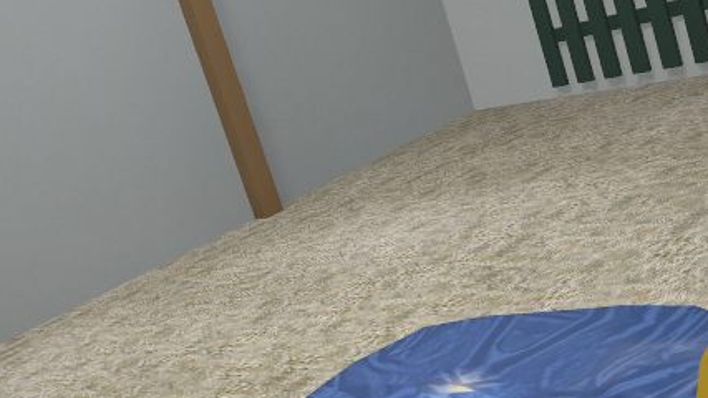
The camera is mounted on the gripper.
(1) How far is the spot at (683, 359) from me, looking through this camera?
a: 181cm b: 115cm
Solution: b
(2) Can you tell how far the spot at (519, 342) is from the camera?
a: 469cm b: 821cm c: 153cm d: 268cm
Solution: c
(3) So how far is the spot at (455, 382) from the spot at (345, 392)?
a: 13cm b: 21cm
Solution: b
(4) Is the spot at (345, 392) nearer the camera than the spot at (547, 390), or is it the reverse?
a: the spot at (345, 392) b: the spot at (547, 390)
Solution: b
